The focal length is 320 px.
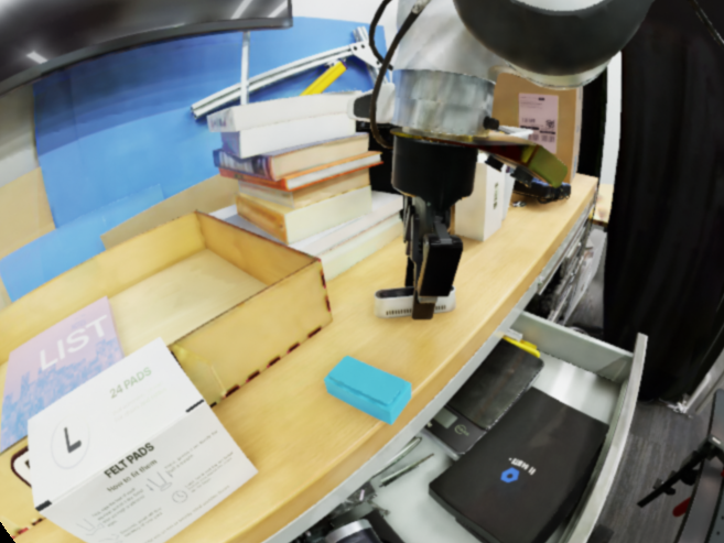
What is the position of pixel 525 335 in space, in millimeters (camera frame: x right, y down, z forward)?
(261, 106, 466)

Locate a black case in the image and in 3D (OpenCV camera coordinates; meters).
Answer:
[536, 453], at (0.188, 0.205, 0.280)

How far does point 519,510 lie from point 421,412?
5.86 inches

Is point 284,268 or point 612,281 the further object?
point 612,281

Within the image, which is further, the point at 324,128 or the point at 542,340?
the point at 542,340

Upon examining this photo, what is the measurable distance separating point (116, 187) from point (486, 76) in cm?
85.1

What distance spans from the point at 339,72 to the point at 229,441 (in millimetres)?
1020

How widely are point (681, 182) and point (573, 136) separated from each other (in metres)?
0.590

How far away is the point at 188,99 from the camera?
2.262 ft

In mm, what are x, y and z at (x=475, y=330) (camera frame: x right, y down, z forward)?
(114, 61, 308)

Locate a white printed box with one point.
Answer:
(126, 503)

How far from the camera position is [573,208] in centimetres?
56.5

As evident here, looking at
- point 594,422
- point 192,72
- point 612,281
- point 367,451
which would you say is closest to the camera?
point 367,451

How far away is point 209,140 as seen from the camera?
77.7 cm

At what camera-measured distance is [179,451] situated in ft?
0.469

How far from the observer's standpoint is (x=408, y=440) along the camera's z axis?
0.279m

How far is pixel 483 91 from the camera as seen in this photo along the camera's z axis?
7.95 inches

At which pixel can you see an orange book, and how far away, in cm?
(291, 184), 35.5 cm

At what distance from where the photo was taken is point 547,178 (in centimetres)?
21.6

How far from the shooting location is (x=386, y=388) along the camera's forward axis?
0.232 meters

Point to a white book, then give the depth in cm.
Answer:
[333, 236], 41.8 cm
